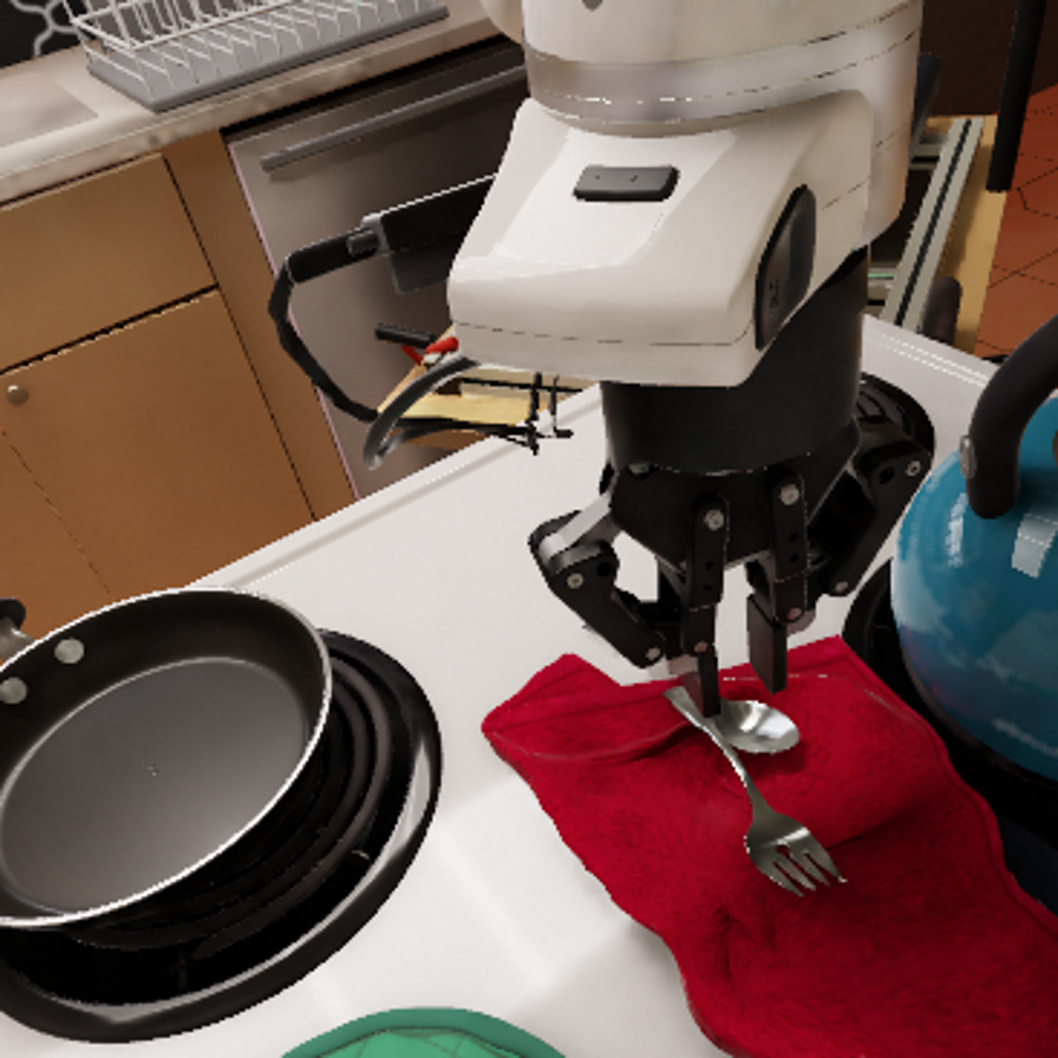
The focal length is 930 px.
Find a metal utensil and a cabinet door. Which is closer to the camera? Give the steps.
Metal utensil: at (762, 828), depth ≈ 37.6 cm
Cabinet door: at (185, 425), depth ≈ 156.3 cm
Compare the depths: 37.6 < 156.3
Closer to the camera: metal utensil
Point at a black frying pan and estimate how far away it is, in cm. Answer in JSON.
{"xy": [223, 716], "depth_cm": 48.8}
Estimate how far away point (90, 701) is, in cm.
51.3
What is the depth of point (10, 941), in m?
0.437
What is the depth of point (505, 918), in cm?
39.8
